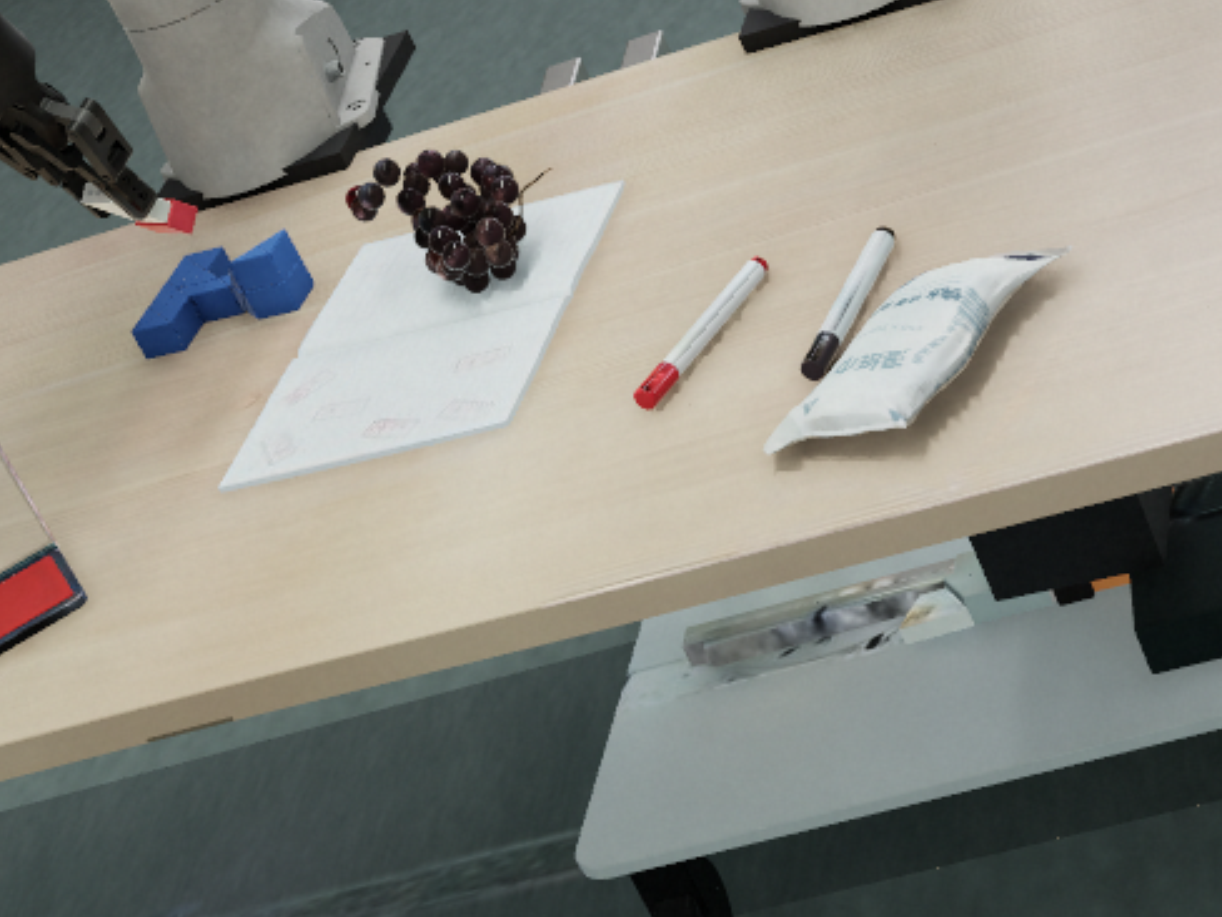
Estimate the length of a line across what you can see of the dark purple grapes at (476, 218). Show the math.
True span ~ 9.3 cm
Opposite edges: (401, 193), (525, 235)
Span in the image = sqrt((525 - 401)**2 + (235 - 193)**2) = 131 px
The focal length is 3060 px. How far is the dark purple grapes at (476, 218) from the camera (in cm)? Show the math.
Distance = focal length * true span / span in the image = 3060 * 9.3 / 131 = 217.2 cm
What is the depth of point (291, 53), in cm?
232.4
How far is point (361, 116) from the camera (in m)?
2.357
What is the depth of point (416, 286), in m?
2.087
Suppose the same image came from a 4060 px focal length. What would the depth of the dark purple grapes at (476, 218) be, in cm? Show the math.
Distance = focal length * true span / span in the image = 4060 * 9.3 / 131 = 288.2 cm
